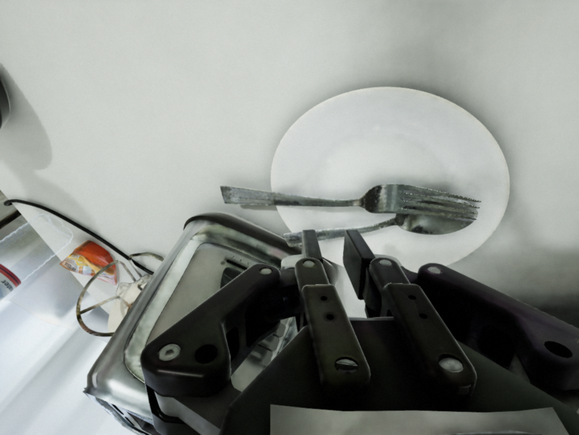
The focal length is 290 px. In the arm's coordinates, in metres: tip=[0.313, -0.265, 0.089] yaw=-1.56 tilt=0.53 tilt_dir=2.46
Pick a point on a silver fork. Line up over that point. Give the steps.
Silver fork: at (379, 199)
Going straight down, the gripper lands at: (354, 168)
Offset right in the picture ≈ 0.025 m
Offset up in the picture ≈ -0.017 m
Picture right, in the arm's axes = (cos(yaw), sin(yaw)) = (cos(-1.56), sin(-1.56)) = (0.011, -1.000)
Picture up, in the arm's axes = (-sin(yaw), cos(yaw)) = (1.000, 0.011)
Move = offset right × picture right + offset up × picture up = 0.025 × (0.011, -1.000) + (-0.017) × (1.000, 0.011) = (-0.017, -0.025) m
Goal = tip + move = (0.313, -0.265) + (-0.017, -0.025) = (0.296, -0.290) m
Length of the move = √((-0.017)² + (-0.025)²) = 0.030 m
Lined up already (within 0.02 m)? 0.030 ≥ 0.02, so no
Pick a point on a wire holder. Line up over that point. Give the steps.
Wire holder: at (80, 297)
Going straight down, the gripper lands at: (354, 168)
Offset right in the picture ≈ -0.314 m
Offset up in the picture ≈ -0.230 m
Picture right, in the arm's axes = (cos(yaw), sin(yaw)) = (cos(-1.56), sin(-1.56)) = (0.011, -1.000)
Picture up, in the arm's axes = (-sin(yaw), cos(yaw)) = (1.000, 0.011)
Move = offset right × picture right + offset up × picture up = -0.314 × (0.011, -1.000) + (-0.230) × (1.000, 0.011) = (-0.233, 0.311) m
Goal = tip + move = (0.313, -0.265) + (-0.233, 0.311) = (0.080, 0.046) m
Length of the move = √((-0.233)² + 0.311²) = 0.389 m
Lined up already (within 0.02 m)? 0.389 ≥ 0.02, so no
